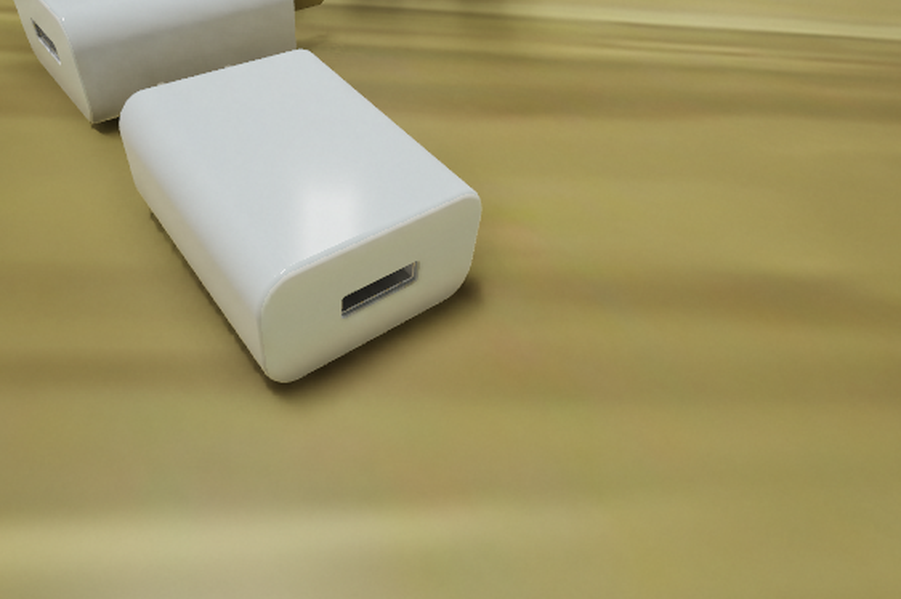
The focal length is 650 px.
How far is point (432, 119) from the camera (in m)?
0.143
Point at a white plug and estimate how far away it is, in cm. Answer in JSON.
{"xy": [226, 178], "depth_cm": 8.7}
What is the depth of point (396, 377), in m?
0.095
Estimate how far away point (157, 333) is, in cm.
9.6
